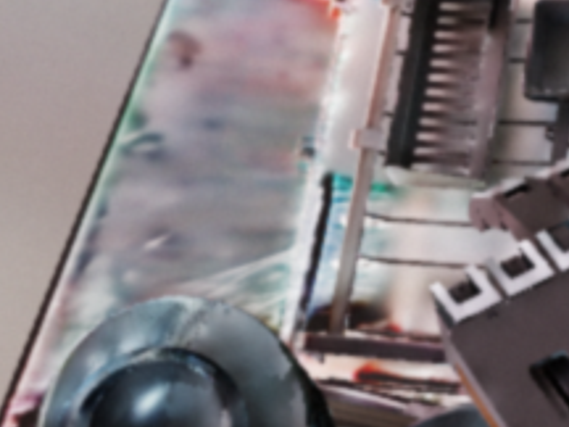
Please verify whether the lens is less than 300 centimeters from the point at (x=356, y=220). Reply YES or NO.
YES
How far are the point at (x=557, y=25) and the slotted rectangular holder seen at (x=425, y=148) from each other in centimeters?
about 14.8 centimeters
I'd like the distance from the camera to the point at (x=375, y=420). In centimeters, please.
about 109.4 centimeters
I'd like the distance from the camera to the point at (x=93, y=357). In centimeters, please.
about 102.6 centimeters
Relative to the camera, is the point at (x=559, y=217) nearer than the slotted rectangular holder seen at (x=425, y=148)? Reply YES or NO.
YES
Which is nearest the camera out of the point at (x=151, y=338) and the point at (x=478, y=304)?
the point at (x=478, y=304)
